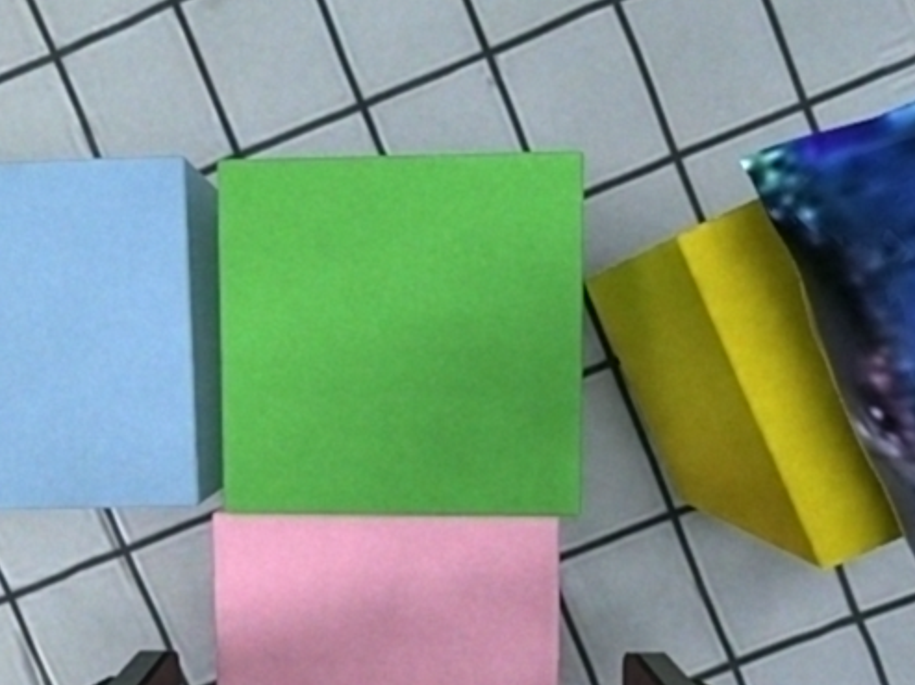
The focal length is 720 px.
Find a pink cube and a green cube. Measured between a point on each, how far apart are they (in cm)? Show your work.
Pink cube: pixel (412, 634), depth ≈ 14.3 cm
Green cube: pixel (445, 369), depth ≈ 13.9 cm
Difference in the image plane ≈ 5.3 cm
Depth difference = 14.3 - 13.9 = 0.4 cm
Straight-line distance = √(difference in the image plane² + depth difference²) = √(5.3² + 0.4²) = 5.3 cm
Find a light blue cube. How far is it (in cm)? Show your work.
Location: (21, 382)
Edges: (30, 161), (37, 508)
Apparent size = √((37 - 30)² + (508 - 161)²) = 347 px
Actual size ≈ 6.9 cm
Distance = focal length × actual size / apparent size = 720 × 6.9 / 347 = 14.3 cm
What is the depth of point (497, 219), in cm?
13.7
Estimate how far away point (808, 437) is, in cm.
13.7
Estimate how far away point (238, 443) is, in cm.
14.2
